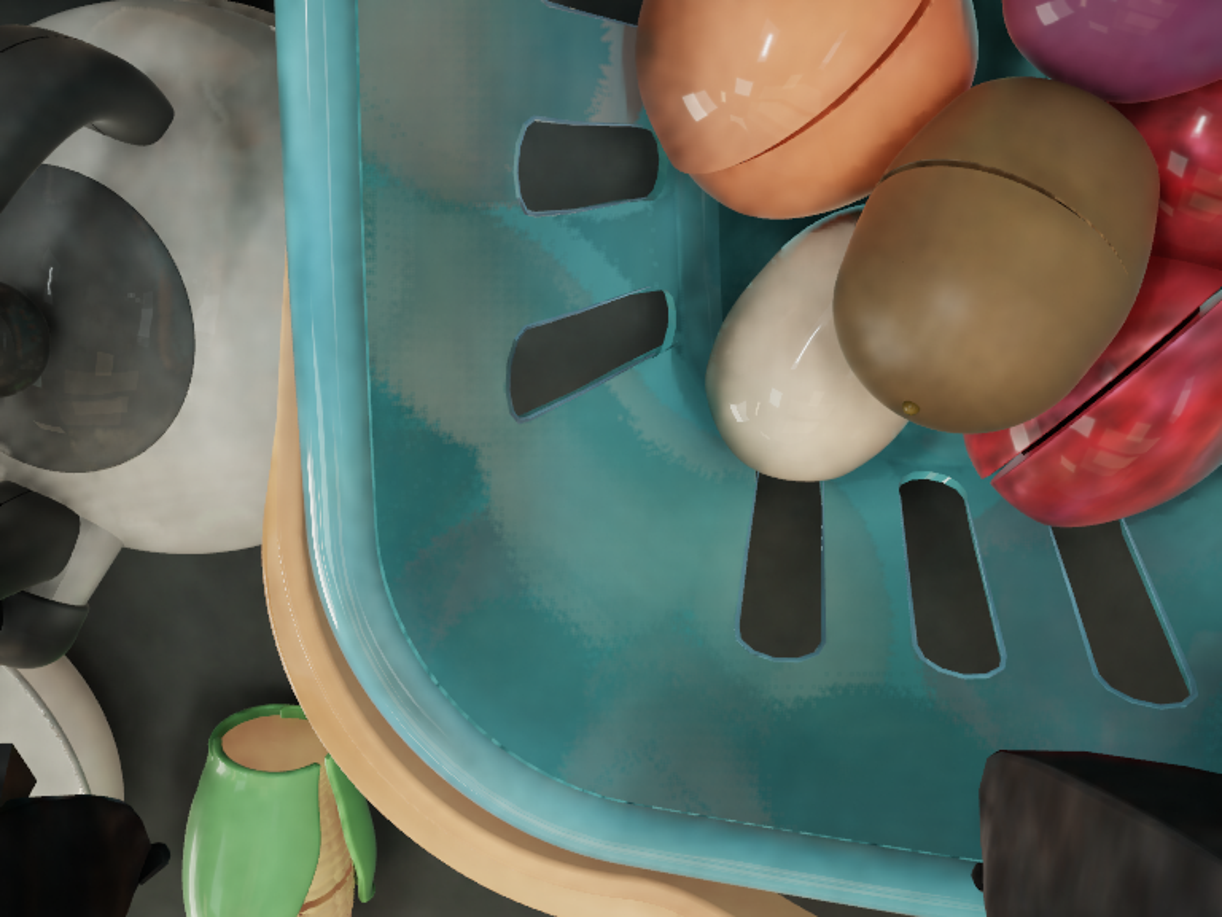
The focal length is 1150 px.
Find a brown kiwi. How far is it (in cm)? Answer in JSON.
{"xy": [1007, 284], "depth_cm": 16.9}
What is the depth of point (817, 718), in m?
0.17
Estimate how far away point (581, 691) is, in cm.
16.7
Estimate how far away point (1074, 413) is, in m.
0.21
